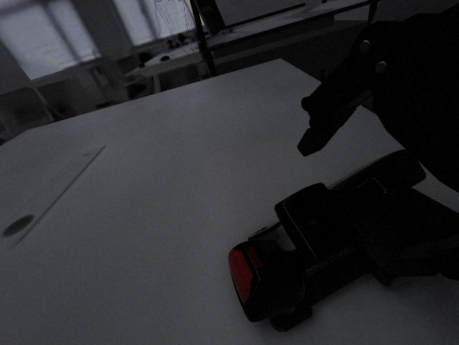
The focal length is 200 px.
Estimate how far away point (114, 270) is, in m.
0.220
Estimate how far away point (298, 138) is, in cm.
33.6
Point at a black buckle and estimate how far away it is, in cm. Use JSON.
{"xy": [331, 225], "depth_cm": 14.9}
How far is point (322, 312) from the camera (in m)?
0.148
